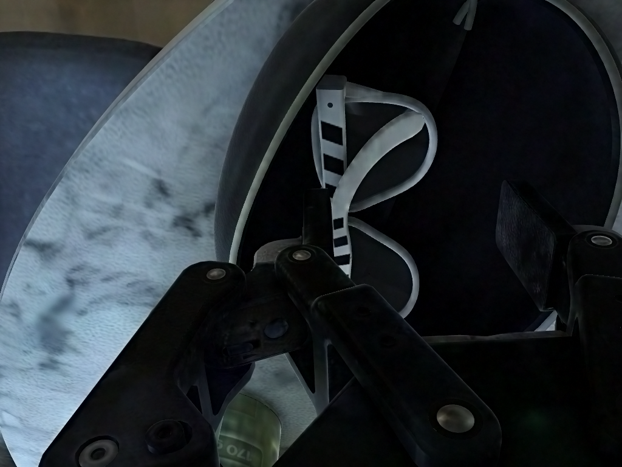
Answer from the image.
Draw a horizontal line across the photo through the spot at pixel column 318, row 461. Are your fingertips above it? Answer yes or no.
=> Yes.
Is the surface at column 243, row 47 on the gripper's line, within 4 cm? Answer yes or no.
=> No.
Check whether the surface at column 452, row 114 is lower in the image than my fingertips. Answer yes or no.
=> No.
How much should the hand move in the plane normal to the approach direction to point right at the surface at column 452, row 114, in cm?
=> Right by 2 cm, then up by 2 cm.
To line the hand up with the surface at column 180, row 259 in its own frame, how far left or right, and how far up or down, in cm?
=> Left by 9 cm, then down by 6 cm.
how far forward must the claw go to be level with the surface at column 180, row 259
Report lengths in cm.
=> 8 cm.
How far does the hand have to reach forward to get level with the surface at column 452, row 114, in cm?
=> 4 cm.
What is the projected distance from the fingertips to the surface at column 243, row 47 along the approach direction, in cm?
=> 4 cm.
